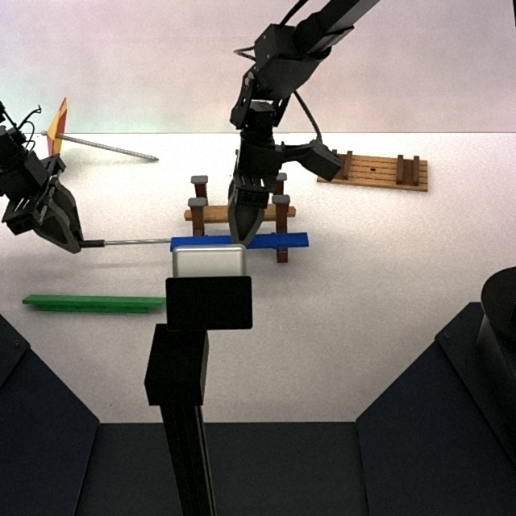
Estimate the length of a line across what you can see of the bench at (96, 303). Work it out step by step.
Real size ~ 19.0 cm
Endpoints: (22, 302), (162, 305)
Apparent size = sqrt((162 - 22)**2 + (305 - 302)**2) = 140 px
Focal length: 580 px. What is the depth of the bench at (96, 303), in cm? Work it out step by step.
Distance from the camera = focal length * real size / apparent size = 580 * 19.0 / 140 = 78.7 cm
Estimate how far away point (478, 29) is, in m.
1.04
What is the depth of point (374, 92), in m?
1.12
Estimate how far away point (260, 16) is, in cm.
103.9
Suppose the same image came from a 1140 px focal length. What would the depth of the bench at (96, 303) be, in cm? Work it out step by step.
Distance from the camera = focal length * real size / apparent size = 1140 * 19.0 / 140 = 154.7 cm
